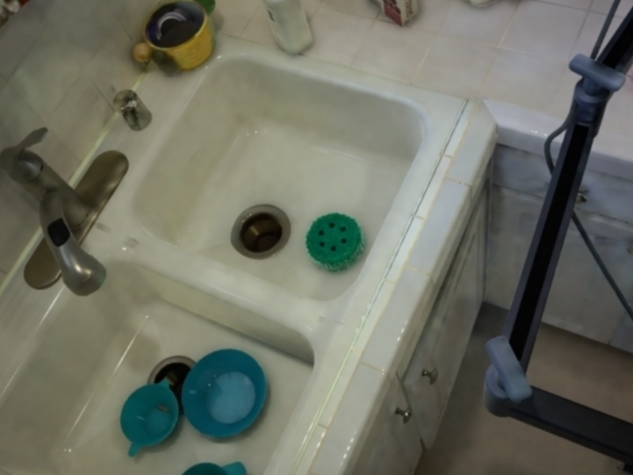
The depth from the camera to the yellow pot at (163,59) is one hundred twenty-four centimetres.
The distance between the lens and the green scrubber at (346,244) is one hundred twenty-six centimetres.
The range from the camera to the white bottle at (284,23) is one hundred nineteen centimetres.
